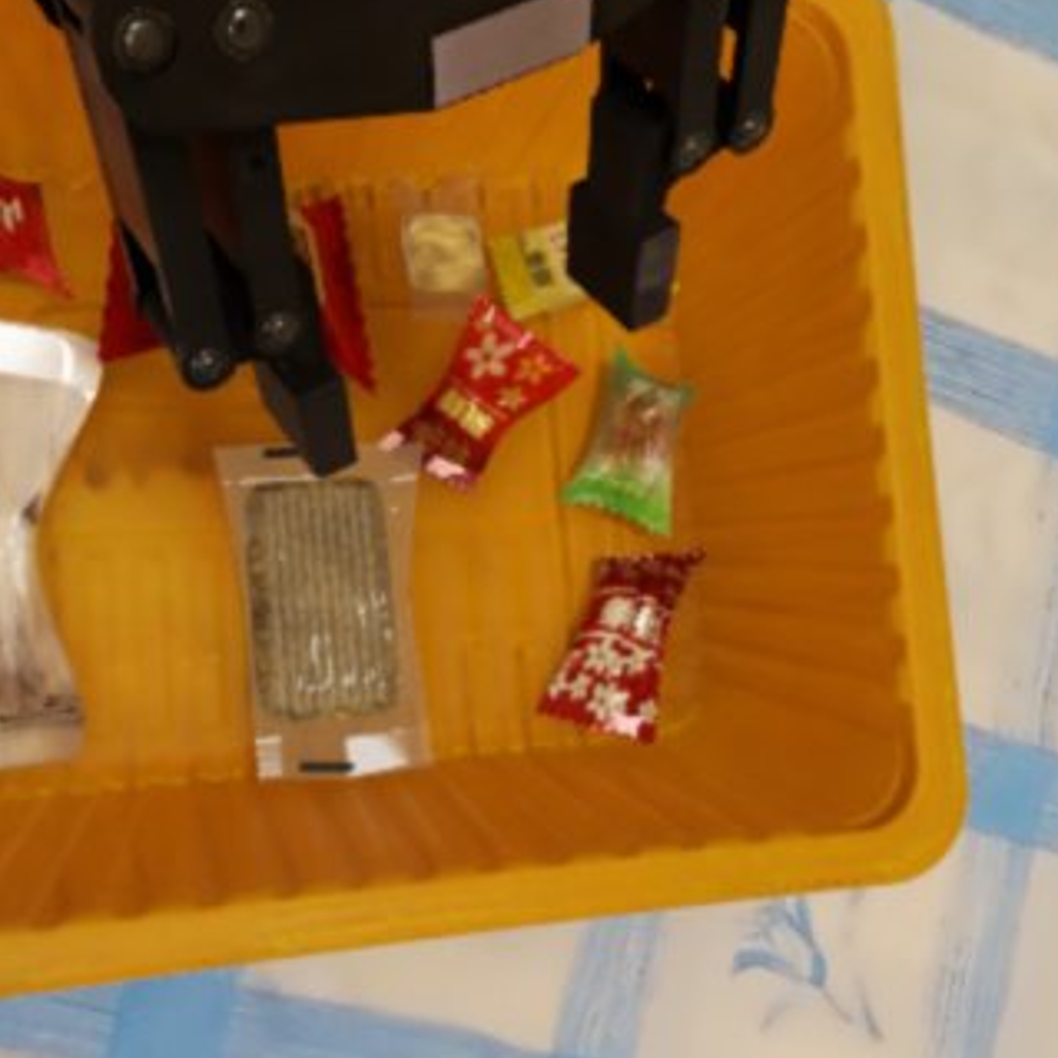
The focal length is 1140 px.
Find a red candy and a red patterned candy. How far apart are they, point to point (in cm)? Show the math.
Red candy: at (515, 369), depth ≈ 29.2 cm
Red patterned candy: at (601, 658), depth ≈ 29.7 cm
Offset across the image ≈ 7.8 cm
Depth offset = 29.7 − 29.2 = 0.5 cm
Total distance = √(offset across the image² + depth offset²) = √(7.8² + 0.5²) = 7.8 cm
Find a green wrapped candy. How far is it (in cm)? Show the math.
Pixel: (631, 442)
Edge pixels: (614, 513), (663, 383)
Apparent size = √((663 − 614)² + (513 − 383)²) = 139 px
Real size ≈ 3.6 cm
Distance from the camera = focal length × real size ÷ apparent size = 1140 × 3.6 ÷ 139 = 29.5 cm
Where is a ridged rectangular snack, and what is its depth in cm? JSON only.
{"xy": [366, 661], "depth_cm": 27.8}
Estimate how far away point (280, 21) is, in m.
0.11
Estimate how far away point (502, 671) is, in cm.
30.6
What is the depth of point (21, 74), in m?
0.26
